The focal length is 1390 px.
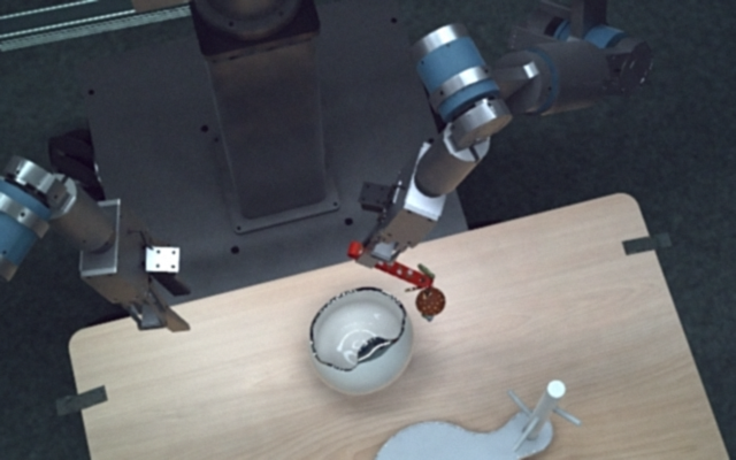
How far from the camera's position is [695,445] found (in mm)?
1803

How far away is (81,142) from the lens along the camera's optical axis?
2.433 metres

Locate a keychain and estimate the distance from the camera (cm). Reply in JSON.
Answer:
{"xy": [429, 297], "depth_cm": 170.8}

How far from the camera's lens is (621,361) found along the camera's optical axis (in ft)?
6.039

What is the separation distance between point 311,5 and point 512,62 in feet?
1.324

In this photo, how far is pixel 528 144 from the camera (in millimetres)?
2638

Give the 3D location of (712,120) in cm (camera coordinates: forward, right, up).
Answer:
(265.1, 65.5, 20.9)

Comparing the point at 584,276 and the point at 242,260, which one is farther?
the point at 242,260

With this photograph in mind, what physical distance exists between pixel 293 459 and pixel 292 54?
51.7 centimetres

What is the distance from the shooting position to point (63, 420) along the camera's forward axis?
8.091 feet

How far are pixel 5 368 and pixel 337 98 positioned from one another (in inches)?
30.78

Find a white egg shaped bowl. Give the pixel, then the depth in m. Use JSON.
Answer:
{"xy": [370, 352], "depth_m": 1.737}

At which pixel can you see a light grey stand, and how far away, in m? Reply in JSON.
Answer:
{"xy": [533, 441], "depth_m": 1.791}

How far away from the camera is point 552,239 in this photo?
189.9 cm

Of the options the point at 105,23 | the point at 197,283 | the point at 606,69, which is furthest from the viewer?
the point at 105,23

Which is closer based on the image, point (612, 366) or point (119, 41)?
point (612, 366)

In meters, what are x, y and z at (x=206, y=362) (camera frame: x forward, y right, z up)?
(1.839, -0.213, -0.175)

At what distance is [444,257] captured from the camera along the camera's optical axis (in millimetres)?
1890

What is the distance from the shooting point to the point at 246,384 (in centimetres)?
182.9

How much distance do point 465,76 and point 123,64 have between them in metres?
1.167
